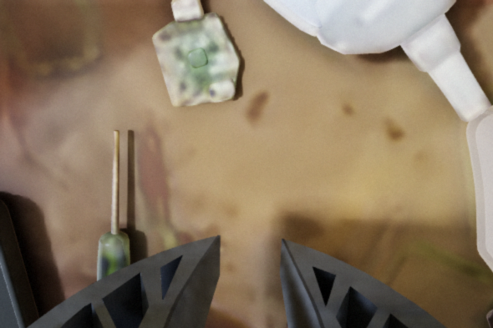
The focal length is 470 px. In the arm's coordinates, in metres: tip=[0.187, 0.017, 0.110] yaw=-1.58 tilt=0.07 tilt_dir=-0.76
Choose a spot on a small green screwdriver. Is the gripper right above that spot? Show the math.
Small green screwdriver: pixel (116, 253)
Going straight down, the gripper lands at: (245, 230)
Offset right in the image ≈ -0.038 m
Offset up in the image ≈ -0.003 m
Image right, in the arm's axes = (cos(yaw), sin(yaw)) = (cos(-1.58), sin(-1.58)) = (-0.009, -1.000)
Image up, in the arm's axes = (-sin(yaw), cos(yaw)) = (1.000, -0.009)
Move = offset right × image right + offset up × image up = -0.038 × (-0.009, -1.000) + (-0.003) × (1.000, -0.009) = (-0.003, 0.038) m
New position = tip + move = (0.187, 0.017) + (-0.003, 0.038) = (0.184, 0.055) m
Distance to move = √((-0.003)² + 0.038²) = 0.038 m
Lined up (within 0.02 m)? 0.038 ≥ 0.02, so no
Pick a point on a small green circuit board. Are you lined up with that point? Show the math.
Small green circuit board: pixel (200, 46)
Going straight down, the gripper lands at: (245, 230)
Offset right in the image ≈ -0.014 m
Offset up in the image ≈ 0.057 m
Image right, in the arm's axes = (cos(yaw), sin(yaw)) = (cos(-1.58), sin(-1.58)) = (-0.009, -1.000)
Image up, in the arm's axes = (-sin(yaw), cos(yaw)) = (1.000, -0.009)
Move = offset right × image right + offset up × image up = -0.014 × (-0.009, -1.000) + 0.057 × (1.000, -0.009) = (0.057, 0.013) m
New position = tip + move = (0.187, 0.017) + (0.057, 0.013) = (0.244, 0.030) m
Distance to move = √(0.057² + 0.013²) = 0.058 m
Lined up (within 0.02 m)? 0.058 ≥ 0.02, so no
